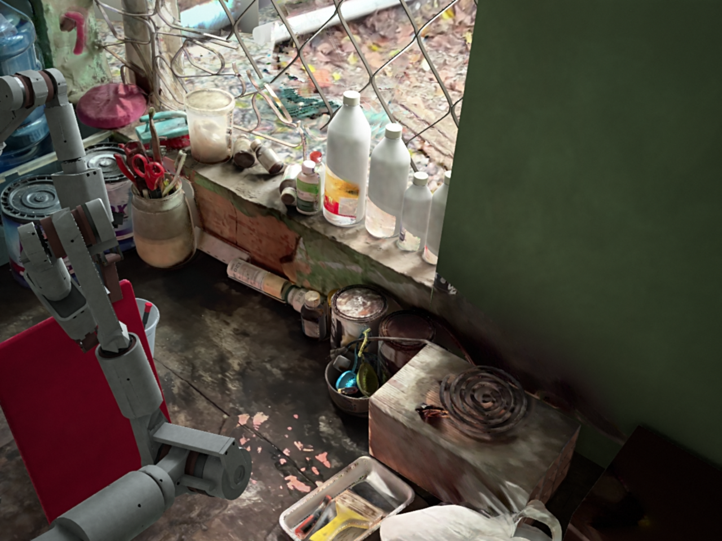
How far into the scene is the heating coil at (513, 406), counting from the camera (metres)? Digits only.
1.36
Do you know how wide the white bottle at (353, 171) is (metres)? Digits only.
0.08
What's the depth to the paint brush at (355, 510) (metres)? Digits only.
1.34
